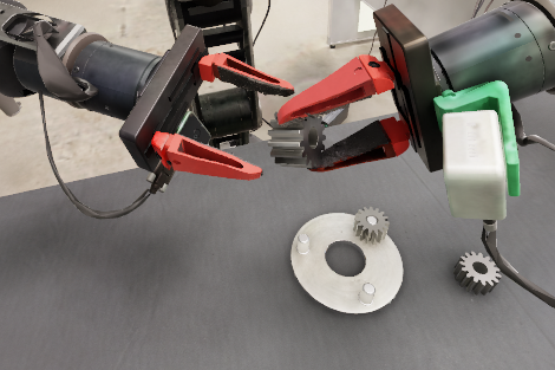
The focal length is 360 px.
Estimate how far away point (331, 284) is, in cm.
43.9
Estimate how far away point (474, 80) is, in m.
0.202
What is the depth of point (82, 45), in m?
0.273
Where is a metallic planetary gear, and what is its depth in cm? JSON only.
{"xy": [360, 229], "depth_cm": 47.3}
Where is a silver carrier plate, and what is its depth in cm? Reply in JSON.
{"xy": [314, 242], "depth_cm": 48.2}
